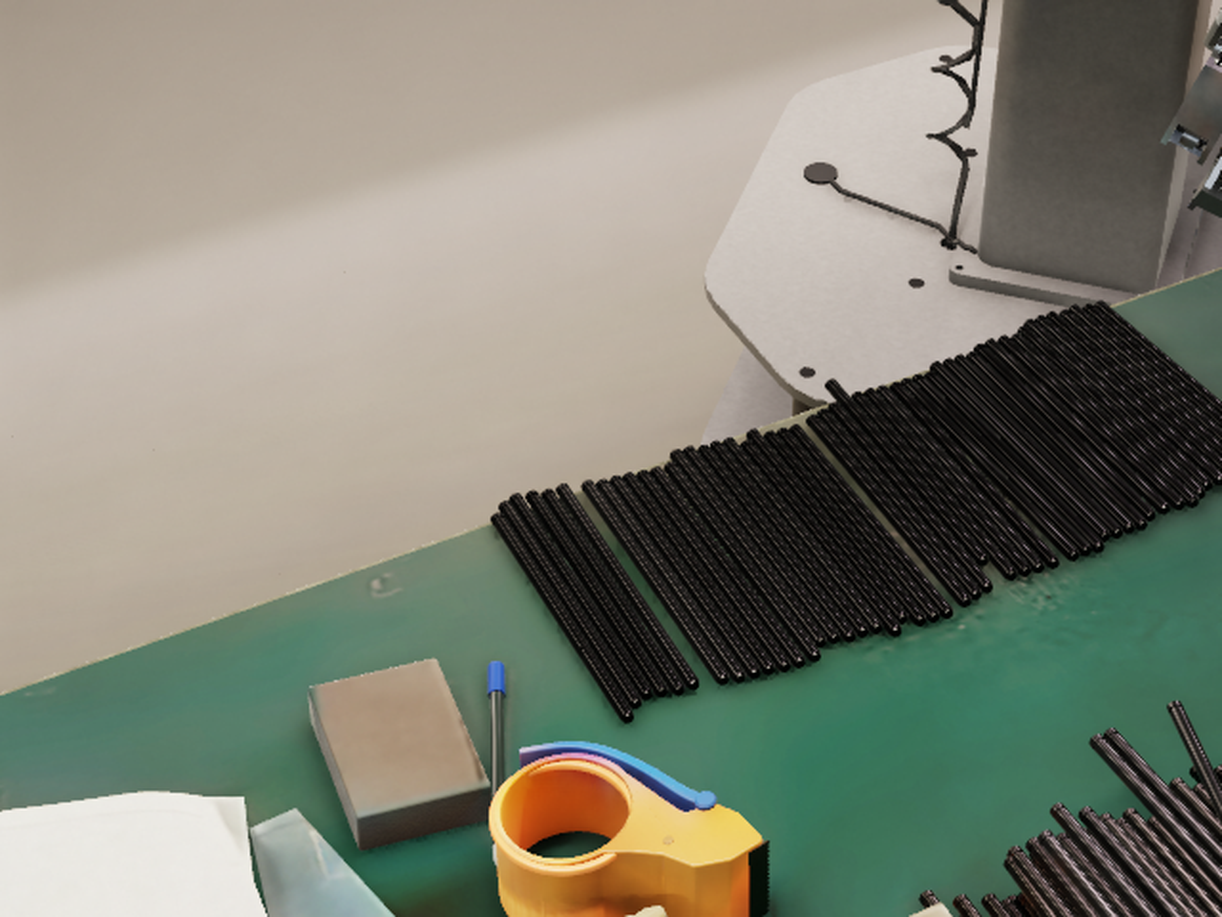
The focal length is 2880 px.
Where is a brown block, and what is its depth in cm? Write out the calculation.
Pixel: (388, 719)
Edge pixels: (332, 778), (465, 727)
Size in pixels = sqrt((465 - 332)**2 + (778 - 727)**2) = 142 px
True size ~ 7.2 cm
Depth = focal length * true size / size in pixels = 2880 * 7.2 / 142 = 146.0 cm
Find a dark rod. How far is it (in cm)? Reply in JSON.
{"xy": [1104, 747], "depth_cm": 142.0}
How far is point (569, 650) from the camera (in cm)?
153.7
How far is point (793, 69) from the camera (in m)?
3.239
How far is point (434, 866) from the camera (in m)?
1.422
